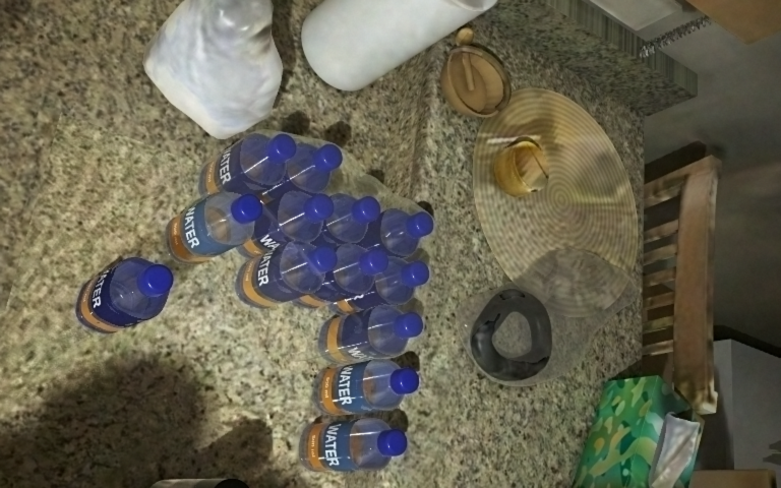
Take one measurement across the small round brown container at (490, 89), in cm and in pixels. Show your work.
Physical size ≈ 11.2 cm
Edge pixels: (448, 57), (501, 110)
Size in the image = √((501 − 448)² + (110 − 57)²) = 75 px
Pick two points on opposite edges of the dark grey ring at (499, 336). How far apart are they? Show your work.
Physical size ≈ 15.7 cm
Edge pixels: (524, 271), (577, 364)
Size in the image = √((577 − 524)² + (364 − 271)²) = 107 px
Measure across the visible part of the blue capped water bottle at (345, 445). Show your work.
Physical size ≈ 6.1 cm
Edge pixels: (345, 420), (345, 471)
Size in the image = 471 − 420 = 51 px
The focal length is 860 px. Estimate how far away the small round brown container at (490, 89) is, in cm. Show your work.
Distance = focal length × physical size ÷ size in the image = 860 × 11.2 ÷ 75 = 128.4 cm
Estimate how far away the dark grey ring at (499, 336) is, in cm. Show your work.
Distance = focal length × physical size ÷ size in the image = 860 × 15.7 ÷ 107 = 126.2 cm
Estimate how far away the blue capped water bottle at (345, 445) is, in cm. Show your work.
Distance = focal length × physical size ÷ size in the image = 860 × 6.1 ÷ 51 = 102.9 cm
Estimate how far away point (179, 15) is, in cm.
97.1
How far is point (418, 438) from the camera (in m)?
1.08
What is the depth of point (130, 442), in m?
0.98
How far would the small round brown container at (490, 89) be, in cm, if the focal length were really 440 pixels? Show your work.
Distance = focal length × physical size ÷ size in the image = 440 × 11.2 ÷ 75 = 65.7 cm
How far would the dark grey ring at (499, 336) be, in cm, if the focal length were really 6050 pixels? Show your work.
Distance = focal length × physical size ÷ size in the image = 6050 × 15.7 ÷ 107 = 887.7 cm
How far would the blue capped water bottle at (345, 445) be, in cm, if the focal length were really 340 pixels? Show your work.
Distance = focal length × physical size ÷ size in the image = 340 × 6.1 ÷ 51 = 40.7 cm
